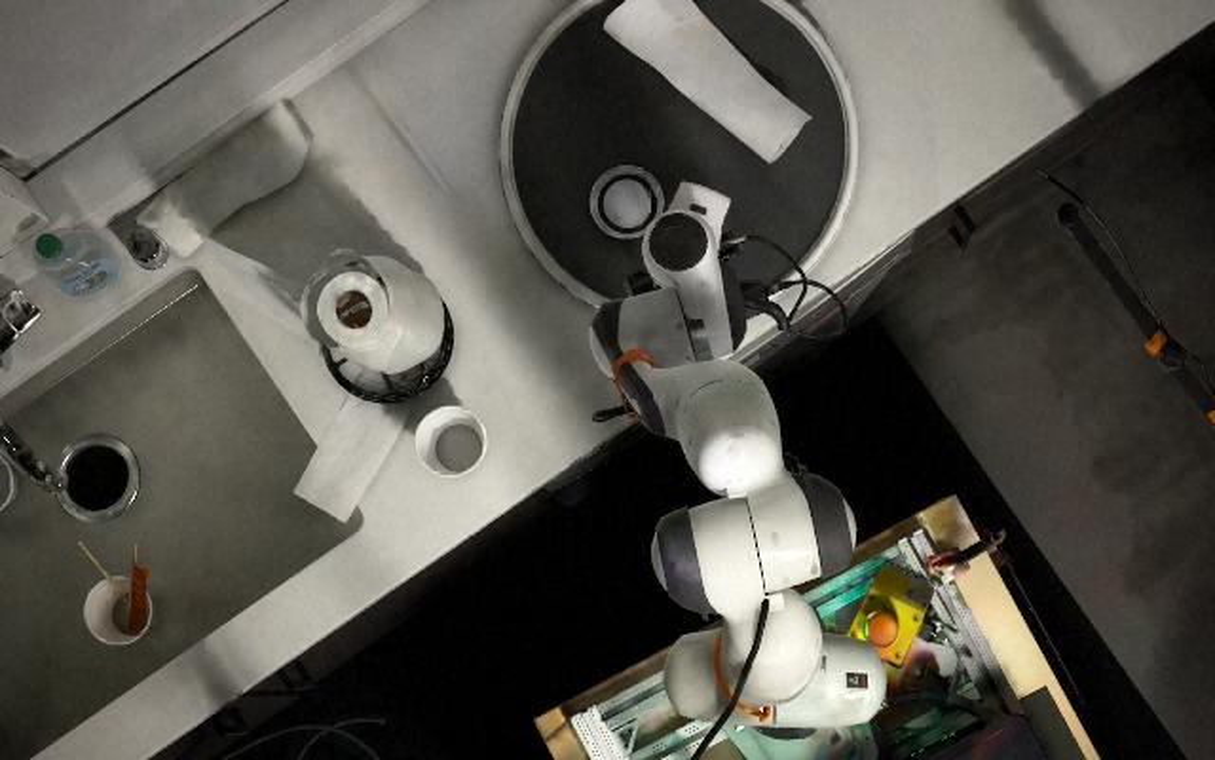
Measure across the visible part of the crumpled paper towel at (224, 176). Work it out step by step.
Physical size ≈ 7.8 cm
Edges: (208, 154), (244, 204)
Apparent size = √((244 - 208)² + (204 - 154)²) = 62 px
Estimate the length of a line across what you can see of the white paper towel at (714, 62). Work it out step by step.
Physical size ≈ 8.8 cm
Edges: (687, 96), (730, 42)
Apparent size = √((730 - 687)² + (96 - 42)²) = 69 px
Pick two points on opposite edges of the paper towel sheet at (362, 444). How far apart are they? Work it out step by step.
Physical size ≈ 8.1 cm
Edges: (330, 426), (385, 458)
Apparent size = √((385 - 330)² + (458 - 426)²) = 64 px
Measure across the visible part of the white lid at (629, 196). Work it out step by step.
Physical size ≈ 9.4 cm
Edges: (600, 227), (652, 174)
Apparent size = √((652 - 600)² + (227 - 174)²) = 74 px
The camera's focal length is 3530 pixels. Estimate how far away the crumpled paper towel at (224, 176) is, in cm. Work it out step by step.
Depth = focal length × physical size / apparent size = 3530 × 7.8 / 62 = 444.1 cm
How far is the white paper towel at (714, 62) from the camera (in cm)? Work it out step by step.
Depth = focal length × physical size / apparent size = 3530 × 8.8 / 69 = 450.2 cm
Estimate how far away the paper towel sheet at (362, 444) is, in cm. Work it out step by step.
Depth = focal length × physical size / apparent size = 3530 × 8.1 / 64 = 446.8 cm
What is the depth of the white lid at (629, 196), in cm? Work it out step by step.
Depth = focal length × physical size / apparent size = 3530 × 9.4 / 74 = 448.4 cm
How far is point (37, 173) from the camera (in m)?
4.399
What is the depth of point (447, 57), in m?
4.486
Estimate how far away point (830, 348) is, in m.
5.287
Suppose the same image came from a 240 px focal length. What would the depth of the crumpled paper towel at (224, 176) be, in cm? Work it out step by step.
Depth = focal length × physical size / apparent size = 240 × 7.8 / 62 = 30.2 cm
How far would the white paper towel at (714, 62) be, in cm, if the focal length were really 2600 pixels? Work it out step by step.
Depth = focal length × physical size / apparent size = 2600 × 8.8 / 69 = 331.6 cm
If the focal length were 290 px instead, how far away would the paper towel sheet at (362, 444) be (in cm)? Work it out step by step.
Depth = focal length × physical size / apparent size = 290 × 8.1 / 64 = 36.7 cm
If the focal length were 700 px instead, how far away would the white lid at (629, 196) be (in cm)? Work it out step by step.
Depth = focal length × physical size / apparent size = 700 × 9.4 / 74 = 88.9 cm
